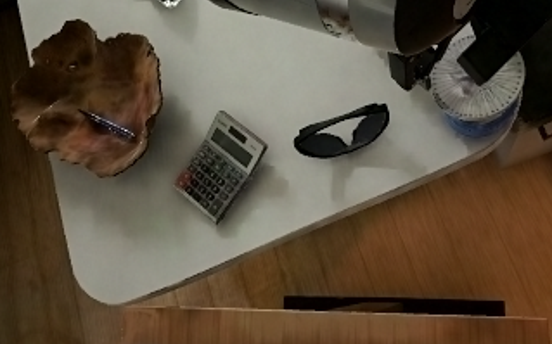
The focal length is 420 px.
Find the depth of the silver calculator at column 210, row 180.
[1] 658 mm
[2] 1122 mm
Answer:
[1] 658 mm
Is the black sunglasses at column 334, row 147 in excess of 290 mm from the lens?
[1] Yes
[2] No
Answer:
[1] Yes
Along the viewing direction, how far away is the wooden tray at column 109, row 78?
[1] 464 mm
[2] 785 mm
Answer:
[2] 785 mm
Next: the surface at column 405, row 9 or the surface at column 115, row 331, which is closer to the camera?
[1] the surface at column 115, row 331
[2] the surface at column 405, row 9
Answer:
[2] the surface at column 405, row 9
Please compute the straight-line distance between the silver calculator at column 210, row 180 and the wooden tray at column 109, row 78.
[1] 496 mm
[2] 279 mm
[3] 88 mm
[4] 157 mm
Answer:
[2] 279 mm
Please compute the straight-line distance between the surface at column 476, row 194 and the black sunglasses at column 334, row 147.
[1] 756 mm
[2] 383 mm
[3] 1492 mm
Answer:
[1] 756 mm
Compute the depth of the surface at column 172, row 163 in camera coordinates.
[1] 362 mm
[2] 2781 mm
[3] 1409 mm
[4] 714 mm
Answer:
[4] 714 mm
